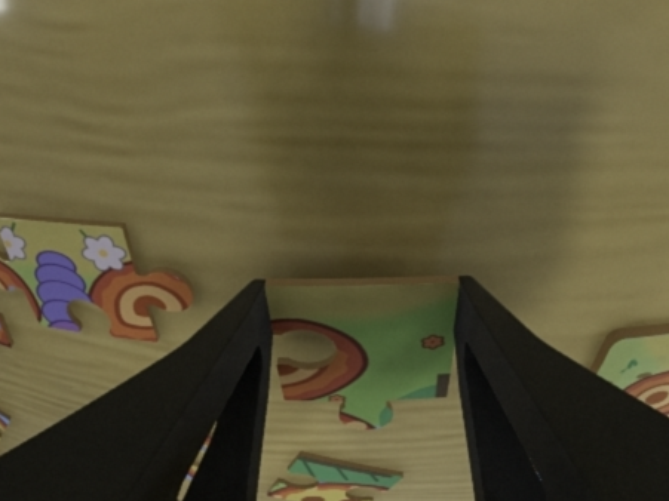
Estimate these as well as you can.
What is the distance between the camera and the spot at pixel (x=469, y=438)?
10.3 centimetres
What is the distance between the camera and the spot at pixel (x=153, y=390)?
7.0 centimetres
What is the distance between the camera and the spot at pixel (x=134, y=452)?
5.6 centimetres
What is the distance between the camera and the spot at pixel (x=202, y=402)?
7.3 centimetres
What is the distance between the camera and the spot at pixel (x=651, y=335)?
14.4 centimetres
